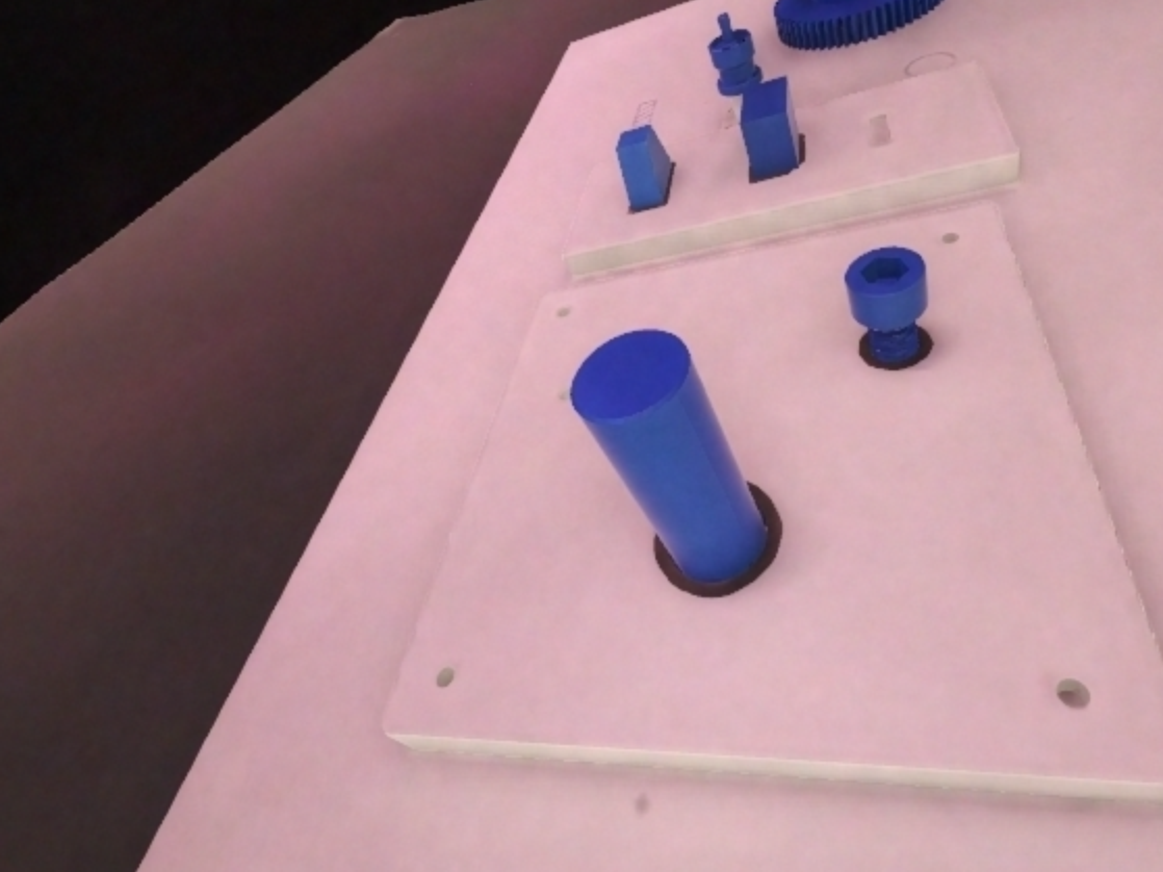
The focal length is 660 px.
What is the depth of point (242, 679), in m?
0.137
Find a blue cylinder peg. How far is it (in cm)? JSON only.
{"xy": [639, 408], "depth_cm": 7.8}
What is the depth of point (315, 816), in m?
0.111
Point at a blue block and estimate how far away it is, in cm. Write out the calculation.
Pixel: (652, 173)
Edge pixels: (636, 128), (655, 203)
Span in the image = sqrt((655 - 636)^2 + (203 - 128)^2) = 77 px
Actual span: about 2.2 cm
Distance = focal length * actual span / span in the image = 660 * 2.2 / 77 = 18.9 cm
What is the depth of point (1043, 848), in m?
0.077
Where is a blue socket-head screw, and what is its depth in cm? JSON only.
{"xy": [893, 296], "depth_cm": 10.7}
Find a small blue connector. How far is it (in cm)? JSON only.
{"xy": [727, 55], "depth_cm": 20.2}
